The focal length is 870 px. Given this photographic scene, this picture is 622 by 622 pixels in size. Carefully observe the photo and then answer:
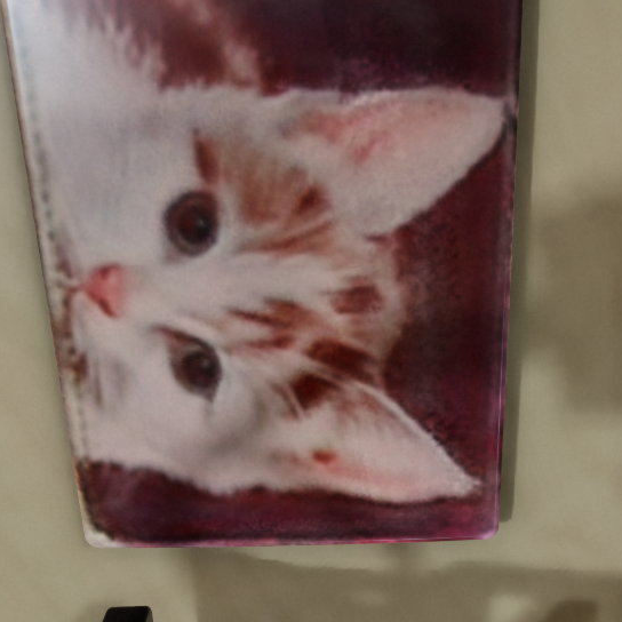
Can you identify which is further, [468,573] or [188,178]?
[468,573]

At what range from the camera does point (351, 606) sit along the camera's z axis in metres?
0.17

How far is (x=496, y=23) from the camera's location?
0.413 feet

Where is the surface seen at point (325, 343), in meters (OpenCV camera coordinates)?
(0.002, 0.005, 0.142)

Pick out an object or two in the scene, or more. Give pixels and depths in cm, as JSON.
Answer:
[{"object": "cat picture slab", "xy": [327, 133], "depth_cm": 13.1}]

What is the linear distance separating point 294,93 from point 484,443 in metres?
0.07

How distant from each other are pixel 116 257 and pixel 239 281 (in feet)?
0.07

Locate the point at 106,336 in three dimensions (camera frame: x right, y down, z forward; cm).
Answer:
(-3.3, 0.4, 14.4)

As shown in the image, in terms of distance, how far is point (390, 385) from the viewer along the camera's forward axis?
144 millimetres

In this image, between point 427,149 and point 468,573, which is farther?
point 468,573

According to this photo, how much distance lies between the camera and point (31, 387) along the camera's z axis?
6.13 inches

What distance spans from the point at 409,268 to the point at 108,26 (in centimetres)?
5.7

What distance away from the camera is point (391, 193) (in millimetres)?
134

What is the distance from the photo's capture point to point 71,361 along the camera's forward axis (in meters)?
0.15

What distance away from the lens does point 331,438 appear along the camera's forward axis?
148 mm

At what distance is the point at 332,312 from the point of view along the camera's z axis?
140 mm

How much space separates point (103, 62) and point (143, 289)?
35 mm
